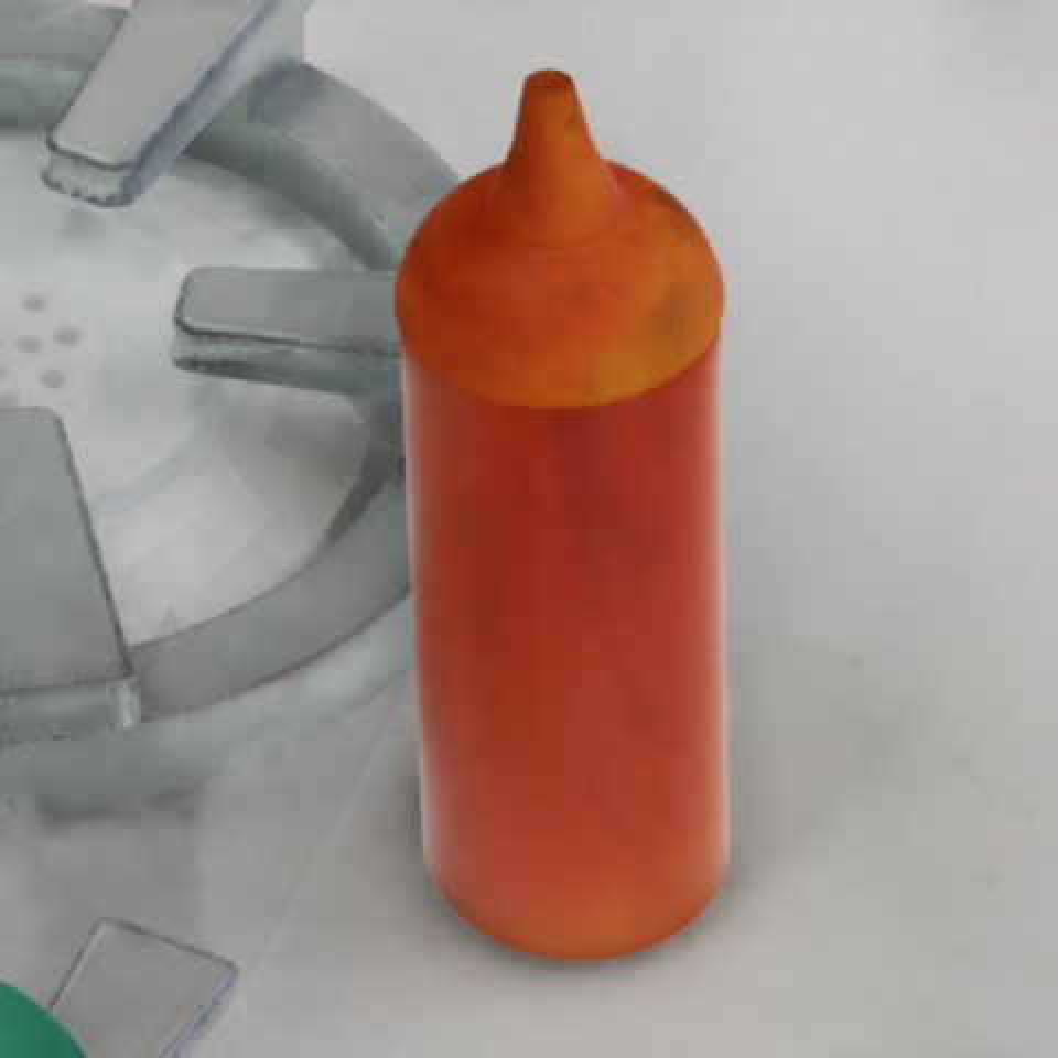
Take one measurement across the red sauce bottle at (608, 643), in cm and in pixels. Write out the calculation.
Actual span ≈ 3.4 cm
Opposite edges: (414, 652), (725, 639)
Span in the image = √((725 − 414)² + (652 − 639)²) = 311 px
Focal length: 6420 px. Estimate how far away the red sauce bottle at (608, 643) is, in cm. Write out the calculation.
Distance = focal length × actual span ÷ span in the image = 6420 × 3.4 ÷ 311 = 70.2 cm
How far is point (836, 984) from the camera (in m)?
0.726
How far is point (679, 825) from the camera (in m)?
0.718
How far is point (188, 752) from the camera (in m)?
0.739
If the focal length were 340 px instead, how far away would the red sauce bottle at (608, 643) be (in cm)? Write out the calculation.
Distance = focal length × actual span ÷ span in the image = 340 × 3.4 ÷ 311 = 3.7 cm
